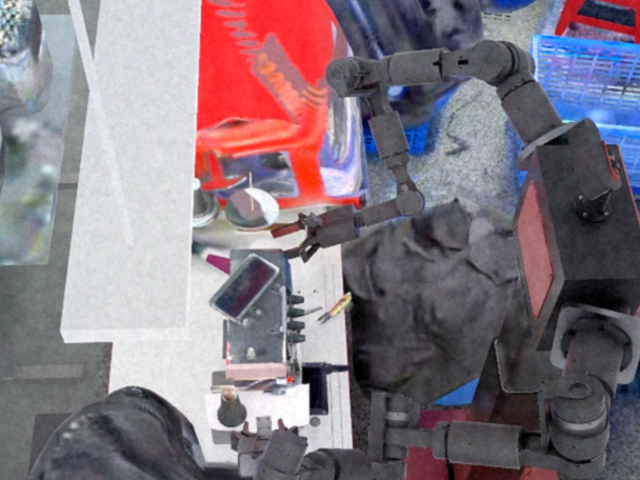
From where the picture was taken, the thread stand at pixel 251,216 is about 8 feet away.
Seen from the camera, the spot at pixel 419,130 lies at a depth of 12 feet.
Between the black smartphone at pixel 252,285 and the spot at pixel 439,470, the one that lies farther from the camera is the spot at pixel 439,470.
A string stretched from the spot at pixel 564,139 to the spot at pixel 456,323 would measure 3 feet.
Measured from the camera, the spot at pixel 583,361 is 6 feet away.
